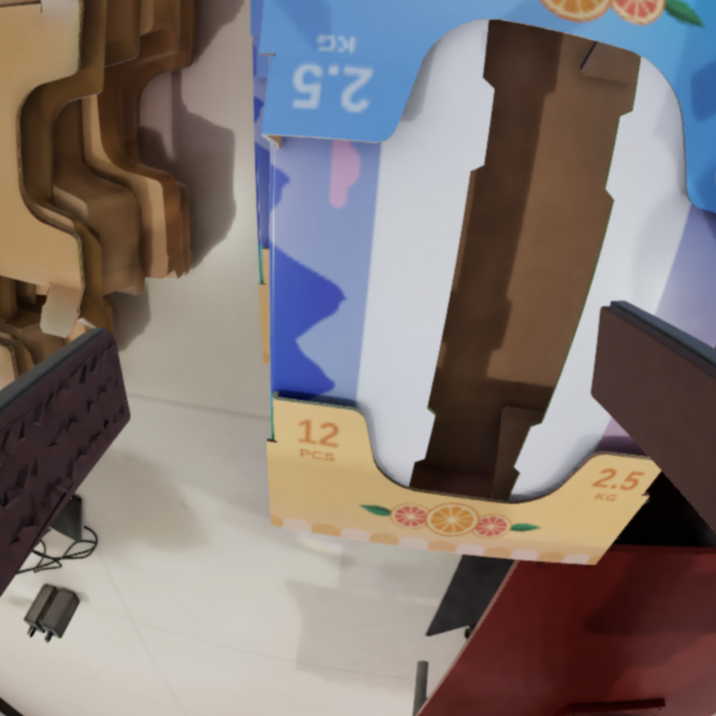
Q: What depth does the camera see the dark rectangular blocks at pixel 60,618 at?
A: 102.9 cm
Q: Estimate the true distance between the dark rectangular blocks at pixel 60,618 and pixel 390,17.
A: 138.7 cm
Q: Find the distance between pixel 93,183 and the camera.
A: 40.1 cm
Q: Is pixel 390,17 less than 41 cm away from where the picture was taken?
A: Yep
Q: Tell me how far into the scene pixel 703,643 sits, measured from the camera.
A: 45.2 cm
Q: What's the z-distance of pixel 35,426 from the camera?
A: 6.4 cm
